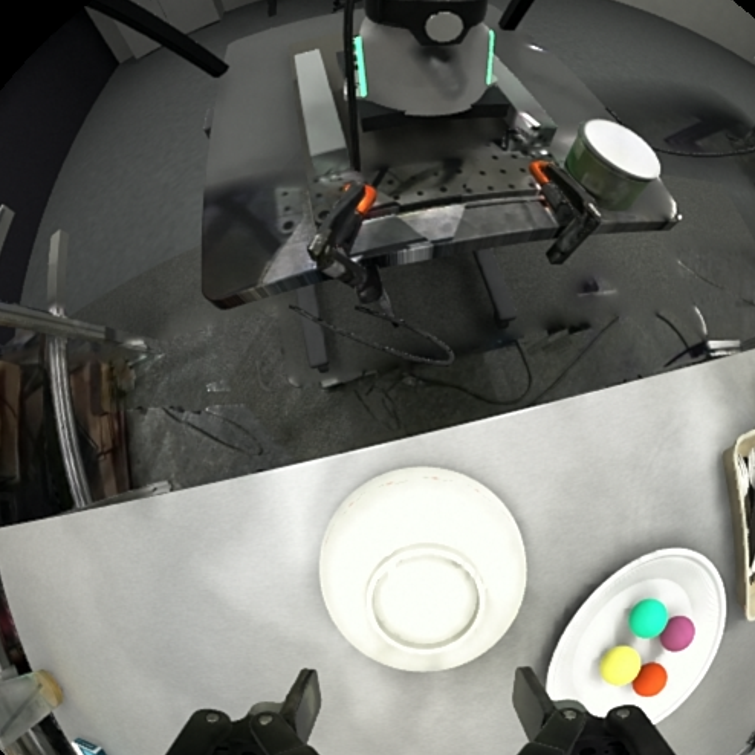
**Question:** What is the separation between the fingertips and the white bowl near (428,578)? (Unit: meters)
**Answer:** I'd put it at 0.081 meters.

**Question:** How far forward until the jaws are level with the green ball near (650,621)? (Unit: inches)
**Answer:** The green ball near (650,621) is 4.3 inches ahead.

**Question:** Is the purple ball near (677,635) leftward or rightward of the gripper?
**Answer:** My answer: right.

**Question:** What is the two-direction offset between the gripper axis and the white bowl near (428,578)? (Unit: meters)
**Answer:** You'd move 0.008 meters right and 0.025 meters up.

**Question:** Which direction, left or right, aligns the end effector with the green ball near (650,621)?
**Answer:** I'm going with right.

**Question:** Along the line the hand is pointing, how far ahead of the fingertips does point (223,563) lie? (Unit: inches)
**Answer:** About 5.8 inches.

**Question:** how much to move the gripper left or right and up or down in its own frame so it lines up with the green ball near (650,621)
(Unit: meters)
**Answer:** It's 0.211 meters right and 0.050 meters down.

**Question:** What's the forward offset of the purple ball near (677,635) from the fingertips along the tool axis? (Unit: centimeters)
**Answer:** 11.1 centimeters more.

